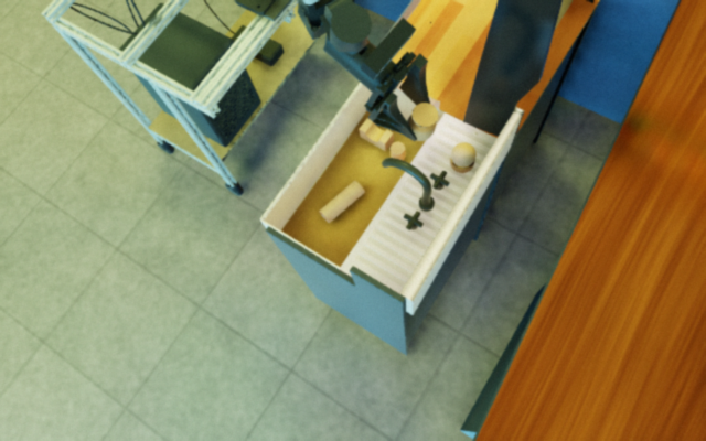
how far away is point column 607, row 61 from the camera in this shot

1.36 meters

How much distance lies between point column 531, row 294 and the pale wooden cylinder at column 345, row 199, point to point?

0.64 meters

Along the viewing direction, how far away is the pale wooden block at column 386, row 138?

1.04 meters

I need to know which of point column 12, row 384 and the pale wooden ball at column 463, row 157 is farther from the camera.

Point column 12, row 384

